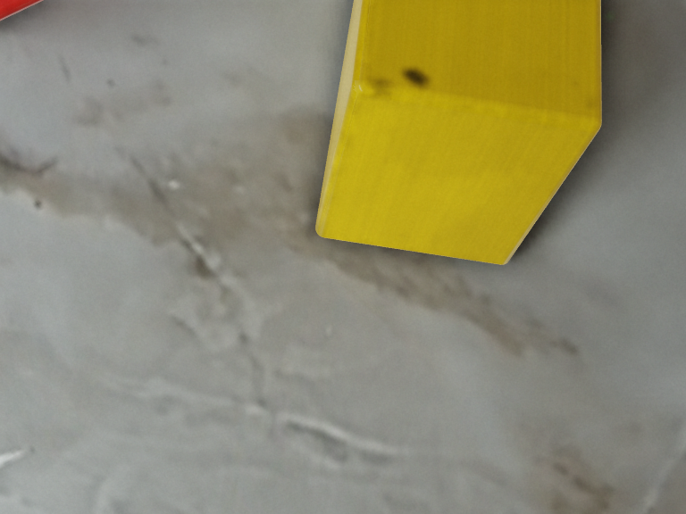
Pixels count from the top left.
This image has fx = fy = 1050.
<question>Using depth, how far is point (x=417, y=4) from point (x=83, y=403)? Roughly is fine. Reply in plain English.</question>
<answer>Going straight from point (x=417, y=4) to point (x=83, y=403) covers 0.08 m.</answer>
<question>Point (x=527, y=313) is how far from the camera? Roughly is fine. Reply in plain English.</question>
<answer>Point (x=527, y=313) has a depth from the camera of 0.16 m.</answer>
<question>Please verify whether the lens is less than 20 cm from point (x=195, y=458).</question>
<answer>Yes.</answer>
